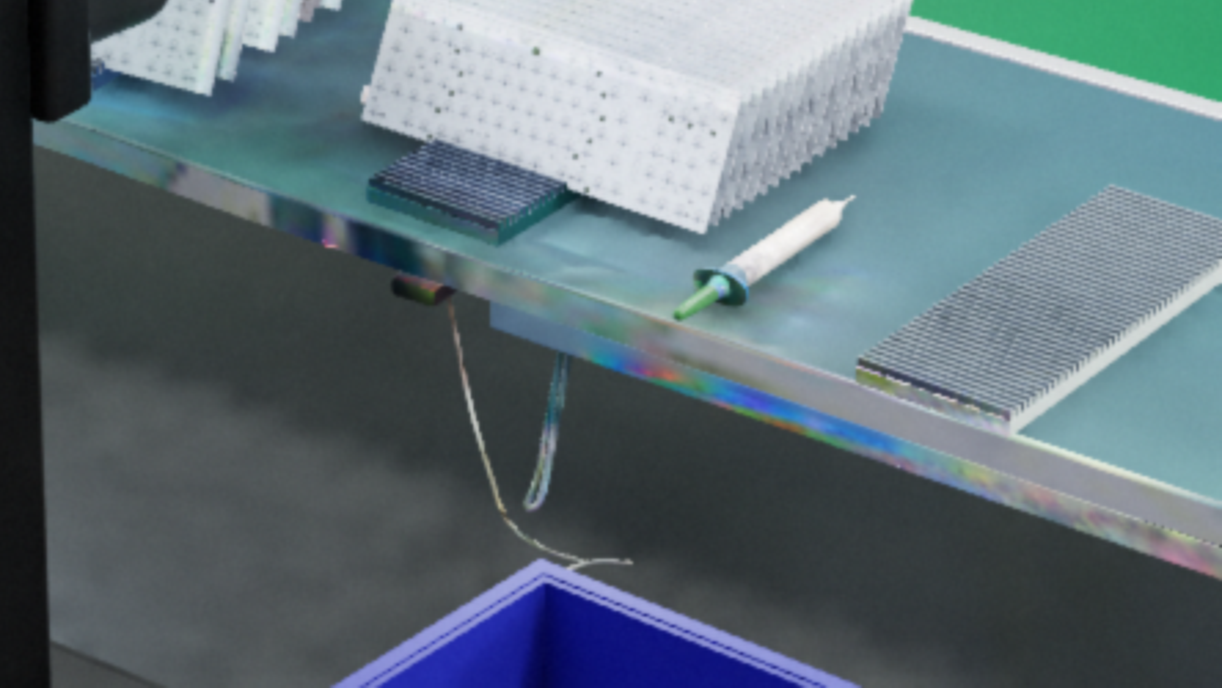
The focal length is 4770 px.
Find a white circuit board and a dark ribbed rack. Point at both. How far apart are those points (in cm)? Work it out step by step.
White circuit board: pixel (422, 59), depth ≈ 427.8 cm
Dark ribbed rack: pixel (449, 196), depth ≈ 416.3 cm
Difference across the image ≈ 12.4 cm
Depth difference = 427.8 − 416.3 = 11.5 cm
Straight-line distance = √(difference across the image² + depth difference²) = √(12.4² + 11.5²) = 16.9 cm
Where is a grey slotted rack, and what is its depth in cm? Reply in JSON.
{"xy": [1127, 251], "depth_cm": 406.4}
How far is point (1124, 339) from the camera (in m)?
3.937
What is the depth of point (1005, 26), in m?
4.560
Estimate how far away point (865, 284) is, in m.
4.056
